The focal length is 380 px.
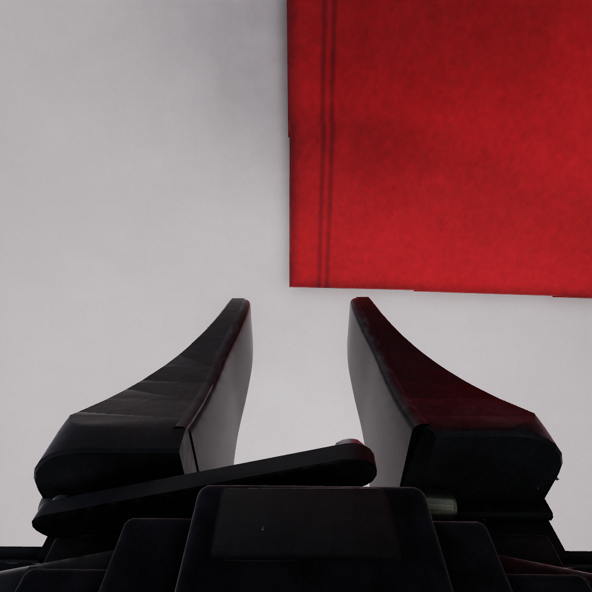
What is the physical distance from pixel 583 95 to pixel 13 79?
244 millimetres

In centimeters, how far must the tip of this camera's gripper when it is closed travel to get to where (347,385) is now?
10.0

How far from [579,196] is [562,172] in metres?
0.01

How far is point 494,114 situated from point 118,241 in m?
0.18

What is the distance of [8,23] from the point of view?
0.524 feet

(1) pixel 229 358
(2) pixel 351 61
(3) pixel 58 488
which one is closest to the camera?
(3) pixel 58 488

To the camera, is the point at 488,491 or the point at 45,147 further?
the point at 45,147

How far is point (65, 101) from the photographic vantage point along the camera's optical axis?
169mm

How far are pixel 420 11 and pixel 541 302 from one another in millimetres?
145

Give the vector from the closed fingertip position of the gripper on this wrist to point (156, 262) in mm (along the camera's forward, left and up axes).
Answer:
(65, 73, 26)

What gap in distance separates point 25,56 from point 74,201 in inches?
2.45

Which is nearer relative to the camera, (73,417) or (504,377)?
(73,417)

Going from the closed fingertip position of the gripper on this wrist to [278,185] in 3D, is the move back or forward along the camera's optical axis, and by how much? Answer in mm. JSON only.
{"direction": "forward", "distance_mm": 49}

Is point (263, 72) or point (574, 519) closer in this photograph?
point (263, 72)

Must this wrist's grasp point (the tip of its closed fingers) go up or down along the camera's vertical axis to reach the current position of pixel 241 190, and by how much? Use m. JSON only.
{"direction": "up", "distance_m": 0.059}

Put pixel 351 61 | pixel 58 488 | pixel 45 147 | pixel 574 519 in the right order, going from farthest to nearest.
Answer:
pixel 574 519
pixel 45 147
pixel 351 61
pixel 58 488

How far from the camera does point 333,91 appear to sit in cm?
15.8

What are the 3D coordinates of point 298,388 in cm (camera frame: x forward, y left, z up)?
(21.7, -0.2, -5.4)

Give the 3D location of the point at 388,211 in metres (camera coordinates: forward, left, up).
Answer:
(0.174, -0.043, 0.039)

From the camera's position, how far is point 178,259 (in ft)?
0.63

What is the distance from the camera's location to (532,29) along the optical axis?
14.7cm

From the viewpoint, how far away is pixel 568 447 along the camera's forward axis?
223mm

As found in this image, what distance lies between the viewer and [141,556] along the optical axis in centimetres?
3.6

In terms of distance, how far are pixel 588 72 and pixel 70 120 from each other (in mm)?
222

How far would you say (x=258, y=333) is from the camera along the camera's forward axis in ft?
0.68

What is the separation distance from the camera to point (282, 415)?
225mm

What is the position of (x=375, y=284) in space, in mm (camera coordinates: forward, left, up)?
(187, -40, 6)
